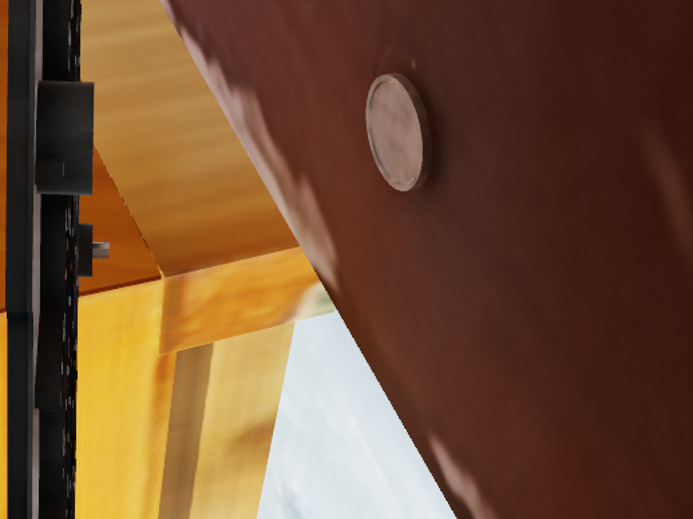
greater camera distance (the coin @ (392, 125), pixel (68, 209)) ... the coin @ (392, 125)
front-most of pixel (50, 24), pixel (380, 83) ... pixel (50, 24)
pixel (395, 169) / the coin @ (392, 125) distance ... 0.008 meters
pixel (28, 216) or pixel (395, 169) farther away ... pixel (395, 169)
pixel (10, 249) observed depth ... 0.114 meters
pixel (19, 138) distance from viewpoint ... 0.113 meters
